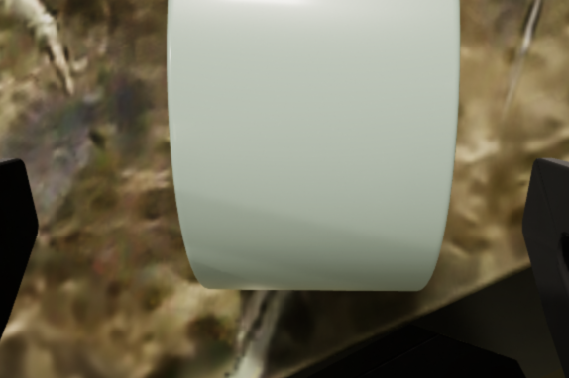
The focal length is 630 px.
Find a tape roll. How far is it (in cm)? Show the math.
Location: (337, 12)
Endpoints: (166, 78), (459, 78)
Apparent size = 459 - 166 = 293 px
True size: about 4.8 cm
Distance = focal length * true size / apparent size = 630 * 4.8 / 293 = 10.3 cm
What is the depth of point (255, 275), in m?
0.12
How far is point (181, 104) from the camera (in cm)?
10.3
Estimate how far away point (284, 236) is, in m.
0.11
